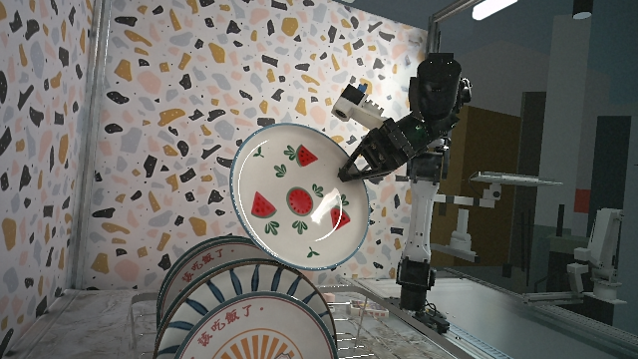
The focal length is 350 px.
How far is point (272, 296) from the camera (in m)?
0.383
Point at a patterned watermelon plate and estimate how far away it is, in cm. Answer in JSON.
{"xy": [277, 194], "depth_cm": 45.2}
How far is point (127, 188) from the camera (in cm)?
92.1
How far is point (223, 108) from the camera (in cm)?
102.8
